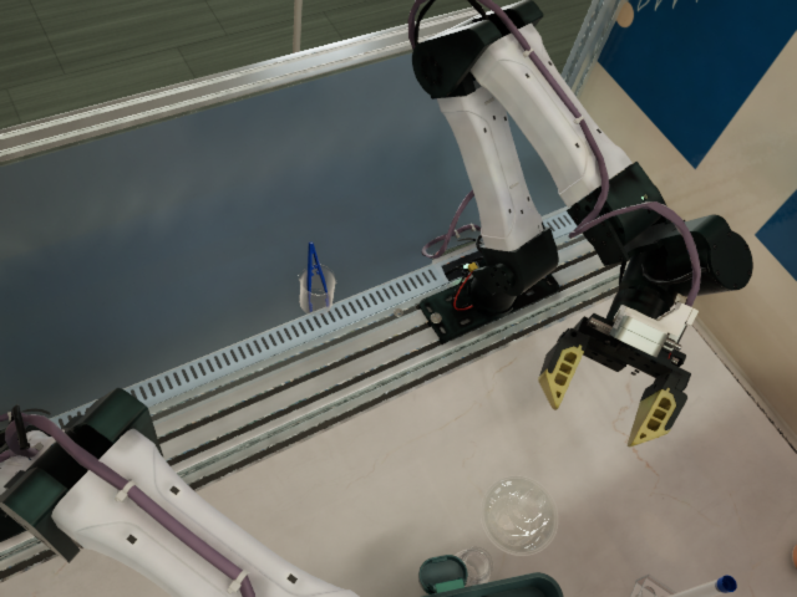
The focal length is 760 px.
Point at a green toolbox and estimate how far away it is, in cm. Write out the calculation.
Position in the image: (450, 570)
Opposite edges: (418, 578), (466, 568)
Size in pixels = √((466 - 418)² + (578 - 568)²) = 49 px
Physical size ≈ 4.9 cm
Distance from the camera = focal length × physical size / size in pixels = 760 × 4.9 / 49 = 76.0 cm
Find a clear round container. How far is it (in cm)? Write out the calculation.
Position in the image: (516, 500)
Opposite edges: (519, 475), (519, 555)
Size in pixels = 555 - 475 = 80 px
Physical size ≈ 8.9 cm
Distance from the camera = focal length × physical size / size in pixels = 760 × 8.9 / 80 = 84.5 cm
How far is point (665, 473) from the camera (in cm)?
95.0
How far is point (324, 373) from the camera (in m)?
0.953
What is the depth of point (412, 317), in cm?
101.5
